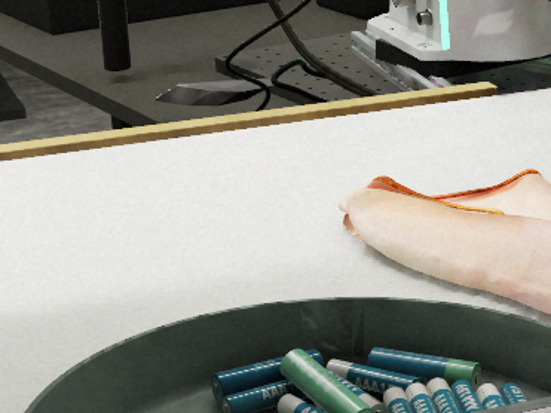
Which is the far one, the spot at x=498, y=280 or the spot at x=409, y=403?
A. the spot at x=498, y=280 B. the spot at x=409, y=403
A
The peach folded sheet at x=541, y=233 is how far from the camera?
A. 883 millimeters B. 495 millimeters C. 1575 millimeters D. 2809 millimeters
A
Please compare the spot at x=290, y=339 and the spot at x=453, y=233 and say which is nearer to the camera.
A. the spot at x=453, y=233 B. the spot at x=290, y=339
B
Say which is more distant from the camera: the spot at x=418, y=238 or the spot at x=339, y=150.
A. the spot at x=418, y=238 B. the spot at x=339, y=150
B
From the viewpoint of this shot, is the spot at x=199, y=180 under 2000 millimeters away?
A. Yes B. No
A
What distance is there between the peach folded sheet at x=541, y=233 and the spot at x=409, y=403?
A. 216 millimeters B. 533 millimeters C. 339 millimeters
A
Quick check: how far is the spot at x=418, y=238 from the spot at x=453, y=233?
20 millimeters
